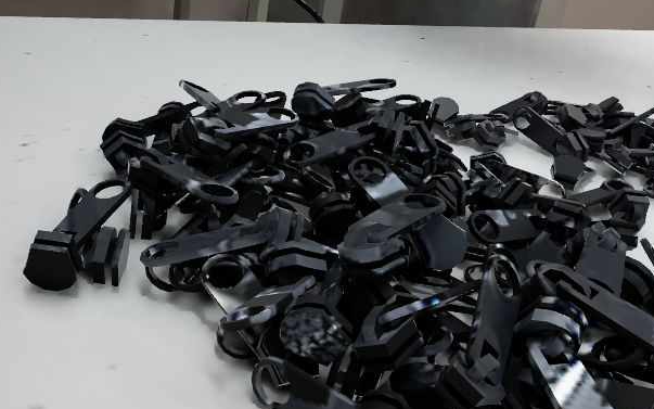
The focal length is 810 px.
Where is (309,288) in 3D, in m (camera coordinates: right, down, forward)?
(-0.003, 0.016, 0.156)

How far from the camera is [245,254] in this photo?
173 mm

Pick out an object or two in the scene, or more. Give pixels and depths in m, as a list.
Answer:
- black zip slider [484, 374]: 0.128 m

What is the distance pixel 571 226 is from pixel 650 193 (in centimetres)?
9.3

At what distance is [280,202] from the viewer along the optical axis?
20.9 cm

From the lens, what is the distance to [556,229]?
19.2cm

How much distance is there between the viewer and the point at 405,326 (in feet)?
0.444

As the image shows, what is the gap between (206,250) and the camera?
16.0cm

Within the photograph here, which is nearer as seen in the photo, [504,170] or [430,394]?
[430,394]

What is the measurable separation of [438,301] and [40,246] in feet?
0.247

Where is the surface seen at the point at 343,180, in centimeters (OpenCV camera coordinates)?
(0.4, -0.6, 21.2)

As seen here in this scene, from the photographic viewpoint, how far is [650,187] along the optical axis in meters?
0.274

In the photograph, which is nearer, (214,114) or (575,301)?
(575,301)

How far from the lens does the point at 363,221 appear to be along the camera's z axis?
150 mm

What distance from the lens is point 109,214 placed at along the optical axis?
0.171 metres

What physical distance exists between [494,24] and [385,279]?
1.666 ft

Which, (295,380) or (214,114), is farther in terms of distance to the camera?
(214,114)

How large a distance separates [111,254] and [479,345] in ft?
0.261
